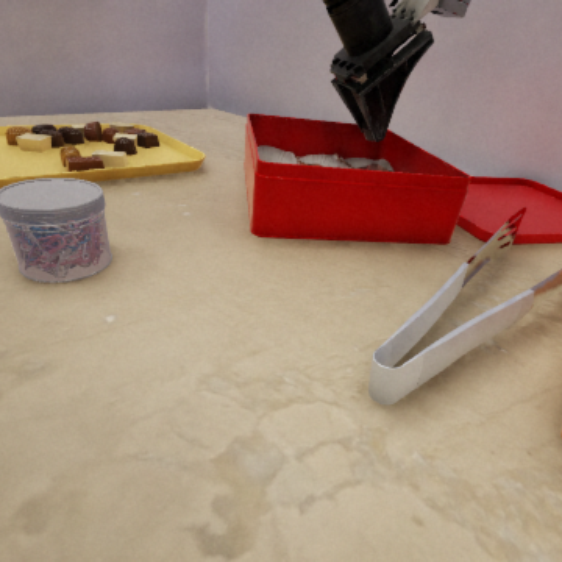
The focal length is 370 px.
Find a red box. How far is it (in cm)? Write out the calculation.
Position in the image: (288, 197)
Opposite edges: (245, 175), (468, 184)
Span in pixels = sqrt((468 - 245)^2 + (184 - 175)^2) = 223 px
Real span: about 20.0 cm
Depth = focal length * real span / span in pixels = 370 * 20.0 / 223 = 33.2 cm
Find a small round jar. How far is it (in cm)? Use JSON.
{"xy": [39, 252], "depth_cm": 22.7}
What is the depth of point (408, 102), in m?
0.687
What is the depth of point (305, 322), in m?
0.236
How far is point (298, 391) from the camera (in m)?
0.188
